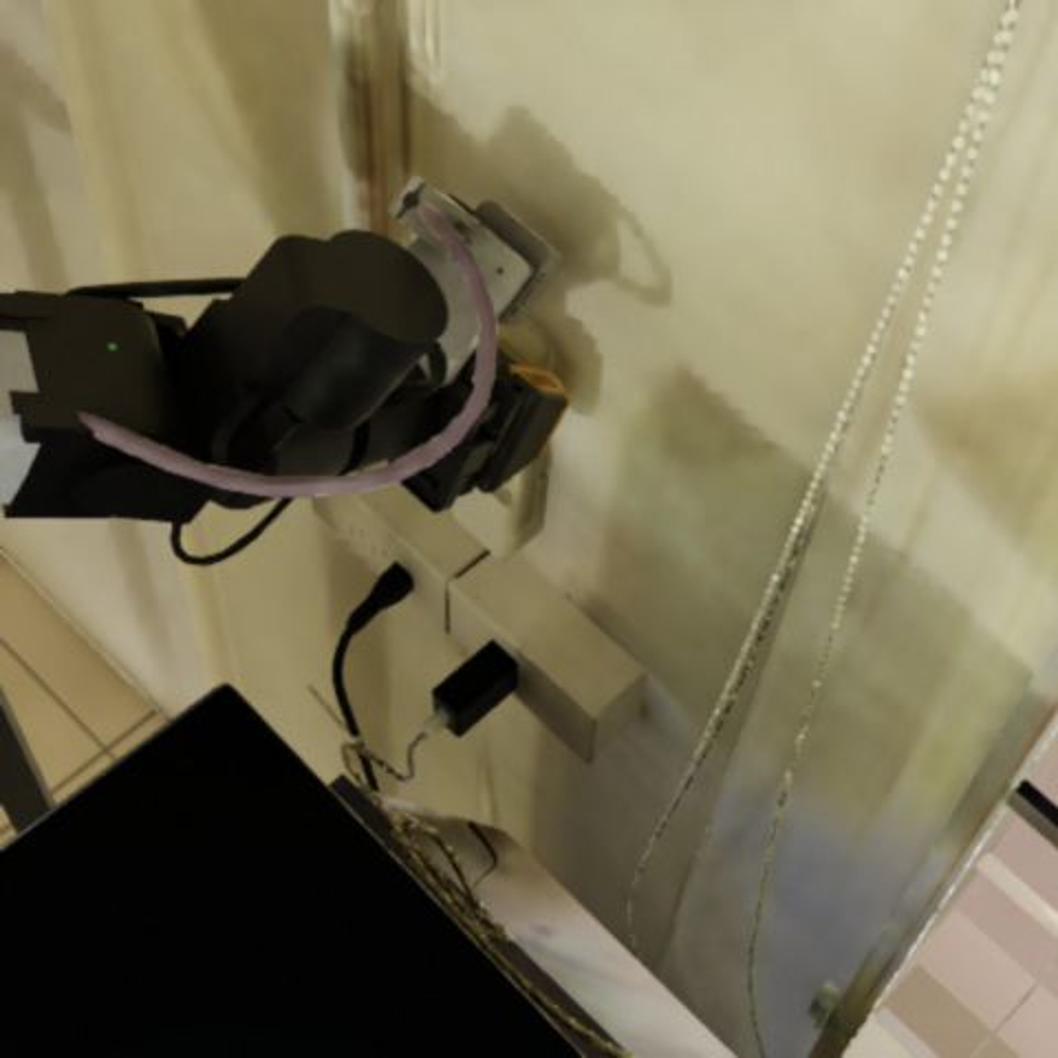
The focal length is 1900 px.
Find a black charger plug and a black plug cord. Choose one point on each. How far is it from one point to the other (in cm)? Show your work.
Black charger plug: at (492, 686), depth ≈ 110.2 cm
Black plug cord: at (395, 578), depth ≈ 114.2 cm
Gap across the image ≈ 8.8 cm
Depth gap = 114.2 − 110.2 = 4.0 cm
Distance = √(gap across the image² + depth gap²) = √(8.8² + 4.0²) = 9.7 cm
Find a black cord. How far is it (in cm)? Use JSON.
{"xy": [353, 737], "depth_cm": 121.6}
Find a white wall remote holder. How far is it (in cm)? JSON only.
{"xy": [499, 514], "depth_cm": 103.6}
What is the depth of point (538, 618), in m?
1.108
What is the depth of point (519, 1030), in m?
0.626
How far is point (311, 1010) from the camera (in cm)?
62.0
